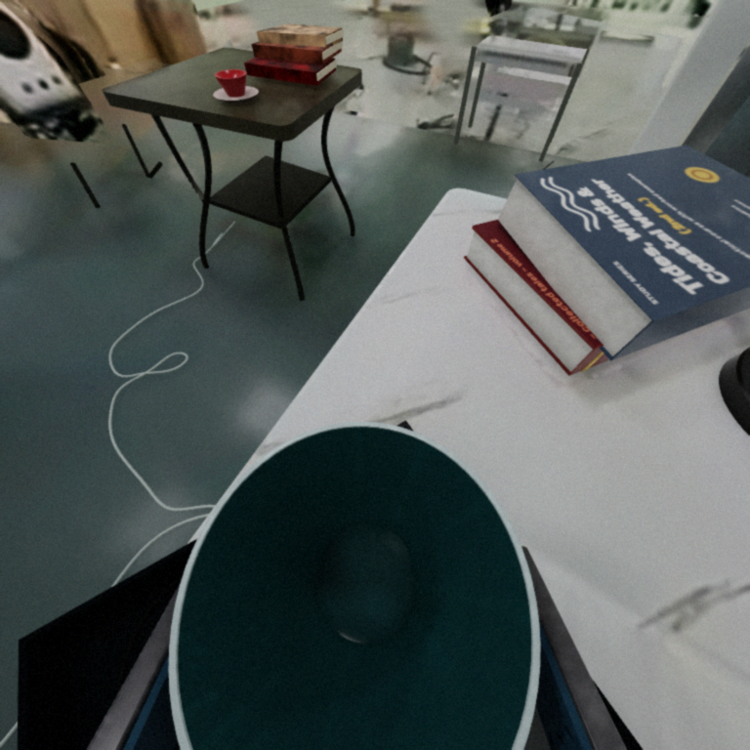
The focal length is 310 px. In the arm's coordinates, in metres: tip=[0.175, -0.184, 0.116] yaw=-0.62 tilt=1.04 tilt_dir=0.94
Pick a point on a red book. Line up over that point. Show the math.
Red book: at (558, 331)
Spot straight below the gripper: (367, 568)
Offset right in the picture ≈ 0.168 m
Offset up in the picture ≈ 0.179 m
Picture right, in the arm's axes = (cos(yaw), sin(yaw)) = (cos(-0.62), sin(-0.62)) = (0.814, -0.581)
Picture up, in the arm's axes = (-sin(yaw), cos(yaw)) = (0.581, 0.814)
Move = offset right × picture right + offset up × picture up = 0.168 × (0.814, -0.581) + 0.179 × (0.581, 0.814) = (0.241, 0.048) m
New position = tip + move = (0.175, -0.184) + (0.241, 0.048) = (0.416, -0.136) m
Distance to move = √(0.241² + 0.048²) = 0.246 m
Lined up to begin with (within 0.02 m)? 0.246 ≥ 0.02, so no
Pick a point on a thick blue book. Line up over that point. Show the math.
Thick blue book: at (689, 236)
Spot straight below the gripper: (367, 568)
Offset right in the picture ≈ 0.268 m
Offset up in the picture ≈ 0.233 m
Picture right, in the arm's axes = (cos(yaw), sin(yaw)) = (cos(-0.62), sin(-0.62)) = (0.814, -0.581)
Picture up, in the arm's axes = (-sin(yaw), cos(yaw)) = (0.581, 0.814)
Move = offset right × picture right + offset up × picture up = 0.268 × (0.814, -0.581) + 0.233 × (0.581, 0.814) = (0.354, 0.034) m
New position = tip + move = (0.175, -0.184) + (0.354, 0.034) = (0.529, -0.150) m
Distance to move = √(0.354² + 0.034²) = 0.356 m
Lined up to begin with (within 0.02 m)? 0.356 ≥ 0.02, so no
